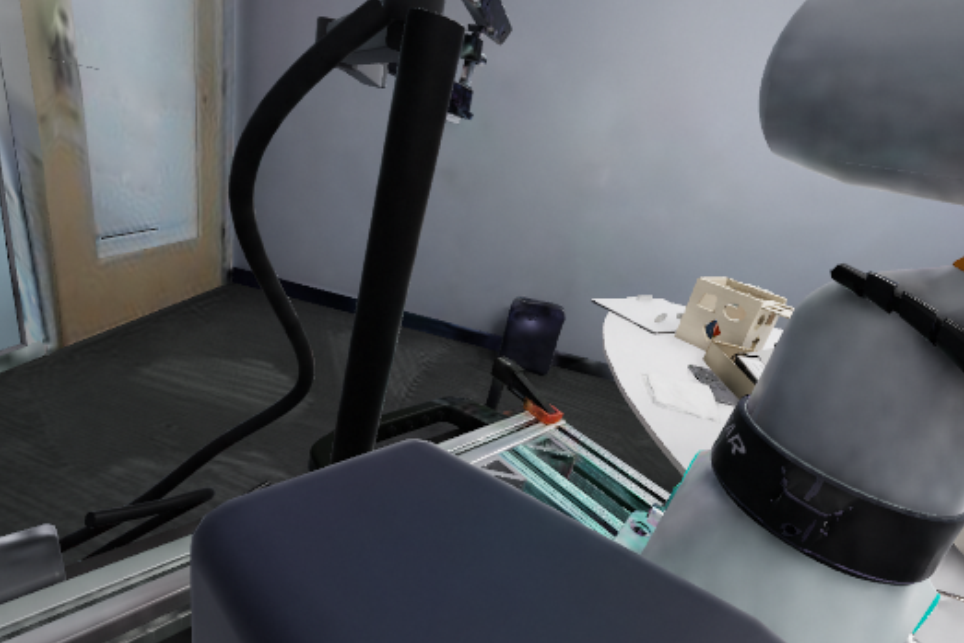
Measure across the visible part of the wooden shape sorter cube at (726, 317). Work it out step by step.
True size ≈ 18.6 cm
Opposite edges: (687, 303), (770, 333)
Size in pixels = sqrt((770 - 687)^2 + (333 - 303)^2) = 88 px
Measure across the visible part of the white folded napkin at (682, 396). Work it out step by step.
True size ≈ 11.3 cm
Opposite edges: (643, 386), (714, 404)
Size in pixels = sqrt((714 - 643)^2 + (404 - 386)^2) = 73 px
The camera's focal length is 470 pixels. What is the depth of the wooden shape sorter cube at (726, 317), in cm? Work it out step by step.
Distance = focal length * true size / size in pixels = 470 * 18.6 / 88 = 99.3 cm
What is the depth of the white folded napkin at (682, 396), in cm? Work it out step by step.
Distance = focal length * true size / size in pixels = 470 * 11.3 / 73 = 72.8 cm
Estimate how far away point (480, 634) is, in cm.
11.9
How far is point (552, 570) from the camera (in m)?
0.144
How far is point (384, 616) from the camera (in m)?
0.123
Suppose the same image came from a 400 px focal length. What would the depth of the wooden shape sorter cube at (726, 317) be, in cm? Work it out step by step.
Distance = focal length * true size / size in pixels = 400 * 18.6 / 88 = 84.5 cm
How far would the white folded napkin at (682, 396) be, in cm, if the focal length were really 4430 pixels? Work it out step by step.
Distance = focal length * true size / size in pixels = 4430 * 11.3 / 73 = 685.7 cm
